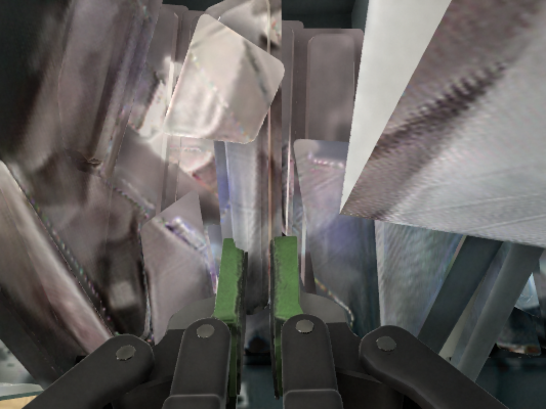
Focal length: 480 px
Query: From this vantage point, how far off is pixel [399, 319]?
Result: 150 millimetres
Query: Need depth of pixel [228, 390] from the camera.
Result: 129 millimetres
Query: Say which is nearer to the lens: pixel [161, 363] or pixel [97, 301].
Result: pixel [161, 363]
